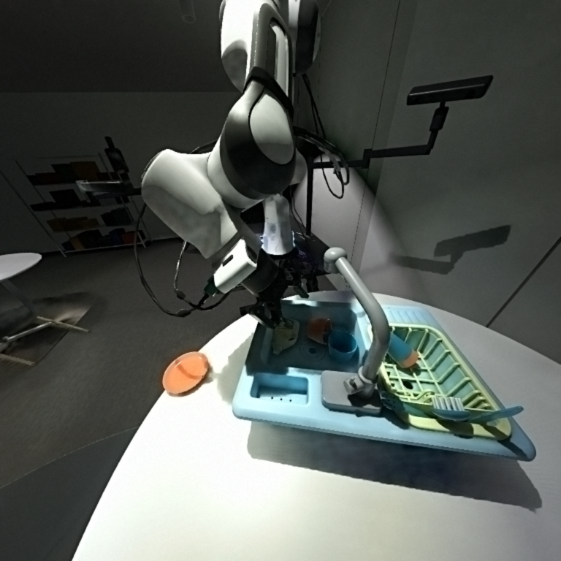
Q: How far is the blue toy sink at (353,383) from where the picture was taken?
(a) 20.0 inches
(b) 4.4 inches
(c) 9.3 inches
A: c
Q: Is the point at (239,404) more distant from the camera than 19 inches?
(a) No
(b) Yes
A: a
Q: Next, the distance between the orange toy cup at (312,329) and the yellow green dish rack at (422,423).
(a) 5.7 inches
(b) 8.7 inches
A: b
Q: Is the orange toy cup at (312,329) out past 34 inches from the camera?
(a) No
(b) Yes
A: a
